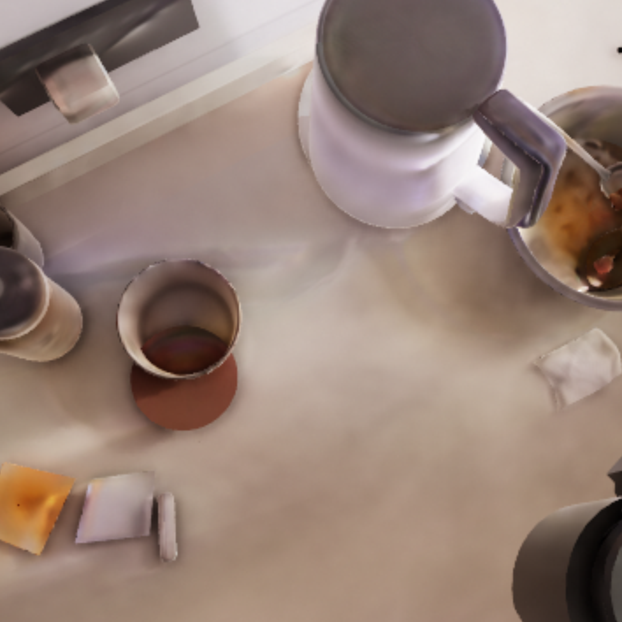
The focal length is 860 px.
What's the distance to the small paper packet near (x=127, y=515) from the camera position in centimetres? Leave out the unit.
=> 78.4
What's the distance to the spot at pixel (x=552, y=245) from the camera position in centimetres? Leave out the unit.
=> 82.4
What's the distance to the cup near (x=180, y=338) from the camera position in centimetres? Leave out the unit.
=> 80.7
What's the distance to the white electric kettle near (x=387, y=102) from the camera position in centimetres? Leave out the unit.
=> 59.2
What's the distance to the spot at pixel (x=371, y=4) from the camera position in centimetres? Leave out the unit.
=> 60.1
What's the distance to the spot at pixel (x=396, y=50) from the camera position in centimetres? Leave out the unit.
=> 59.5
